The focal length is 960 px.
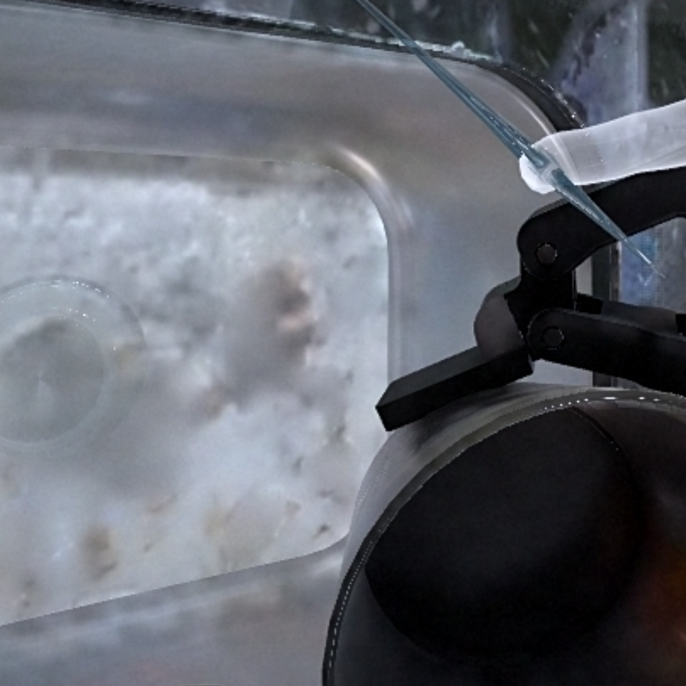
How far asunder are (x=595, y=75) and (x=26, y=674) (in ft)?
1.28

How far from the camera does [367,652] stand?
0.22 m

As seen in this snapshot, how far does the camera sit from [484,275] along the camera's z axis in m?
0.55

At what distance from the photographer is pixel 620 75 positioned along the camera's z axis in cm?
45.7

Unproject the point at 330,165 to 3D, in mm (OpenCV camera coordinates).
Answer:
(-7, -103, 552)

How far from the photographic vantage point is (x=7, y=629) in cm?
48.5

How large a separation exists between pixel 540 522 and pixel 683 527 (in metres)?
0.04

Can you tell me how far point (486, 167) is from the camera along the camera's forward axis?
20.03 inches

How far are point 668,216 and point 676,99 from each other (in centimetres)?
32.4

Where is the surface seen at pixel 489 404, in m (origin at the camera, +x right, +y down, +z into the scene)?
(0.028, 0.012, 0.185)

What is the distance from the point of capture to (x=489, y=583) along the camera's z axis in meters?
0.25

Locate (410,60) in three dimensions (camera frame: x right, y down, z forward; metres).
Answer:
(0.029, -0.124, 0.410)

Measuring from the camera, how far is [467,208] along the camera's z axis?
1.778 ft

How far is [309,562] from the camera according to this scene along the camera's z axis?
1.870ft

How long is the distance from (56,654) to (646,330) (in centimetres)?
38.1

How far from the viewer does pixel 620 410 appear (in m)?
0.21
